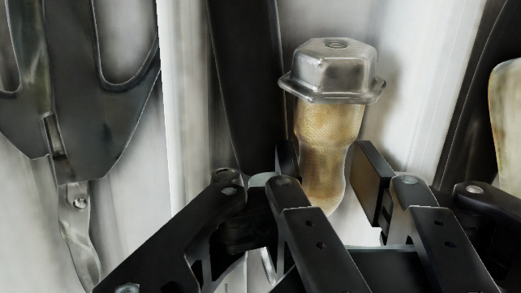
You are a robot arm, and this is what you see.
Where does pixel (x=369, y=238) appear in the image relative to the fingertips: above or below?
Below.
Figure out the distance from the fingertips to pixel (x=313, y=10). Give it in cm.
6.5 cm.
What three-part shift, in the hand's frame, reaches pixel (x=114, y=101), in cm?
9.3 cm to the left / 2.5 cm up / 0.8 cm forward.
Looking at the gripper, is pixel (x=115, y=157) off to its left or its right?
Left.
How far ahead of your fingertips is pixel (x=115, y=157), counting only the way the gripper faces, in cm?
1.0 cm.
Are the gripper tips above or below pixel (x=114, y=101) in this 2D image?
Below.
